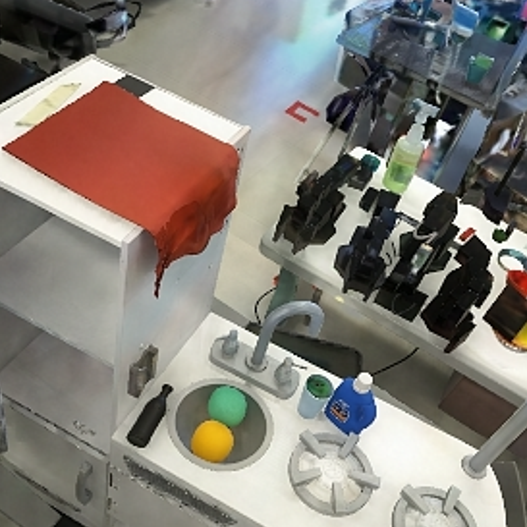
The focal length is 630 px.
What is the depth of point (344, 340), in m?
2.323
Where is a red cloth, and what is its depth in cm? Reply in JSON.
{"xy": [178, 201], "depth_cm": 70.9}
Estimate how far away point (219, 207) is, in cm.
79.6
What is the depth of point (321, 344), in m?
2.108
